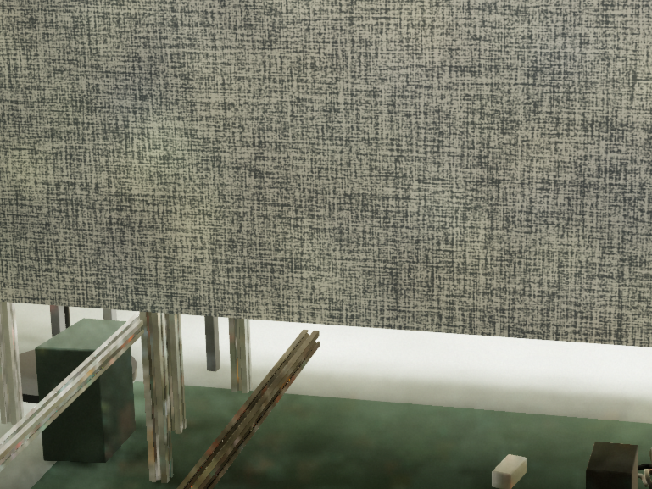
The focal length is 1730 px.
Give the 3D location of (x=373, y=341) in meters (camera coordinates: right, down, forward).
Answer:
(0.119, 0.242, 4.347)

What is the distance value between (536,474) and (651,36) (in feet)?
5.053

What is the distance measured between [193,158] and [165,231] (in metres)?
0.121

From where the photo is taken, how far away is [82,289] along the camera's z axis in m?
2.555

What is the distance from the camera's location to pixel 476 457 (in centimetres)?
366.5

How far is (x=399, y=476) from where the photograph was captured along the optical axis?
358.2cm

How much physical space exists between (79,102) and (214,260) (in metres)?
0.297

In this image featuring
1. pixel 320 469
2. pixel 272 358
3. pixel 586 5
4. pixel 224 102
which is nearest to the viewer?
pixel 586 5

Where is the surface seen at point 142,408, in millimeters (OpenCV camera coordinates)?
(-419, 376, 3957)

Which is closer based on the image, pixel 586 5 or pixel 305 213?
pixel 586 5

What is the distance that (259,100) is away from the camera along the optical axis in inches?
94.27

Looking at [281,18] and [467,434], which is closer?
[281,18]

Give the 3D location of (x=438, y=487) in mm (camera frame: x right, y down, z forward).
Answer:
(229, 495, 3529)

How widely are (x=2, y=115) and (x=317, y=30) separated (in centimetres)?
49.5

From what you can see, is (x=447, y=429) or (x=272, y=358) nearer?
(x=447, y=429)

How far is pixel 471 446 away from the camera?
3.719 m

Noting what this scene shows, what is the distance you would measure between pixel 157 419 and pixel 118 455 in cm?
22.4

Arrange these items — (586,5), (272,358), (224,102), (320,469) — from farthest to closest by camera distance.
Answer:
1. (272,358)
2. (320,469)
3. (224,102)
4. (586,5)

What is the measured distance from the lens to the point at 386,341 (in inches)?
171.07

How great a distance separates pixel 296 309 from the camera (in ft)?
8.119

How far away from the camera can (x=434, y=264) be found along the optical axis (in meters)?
2.399

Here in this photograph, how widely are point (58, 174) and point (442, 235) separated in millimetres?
570

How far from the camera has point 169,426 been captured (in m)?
3.569
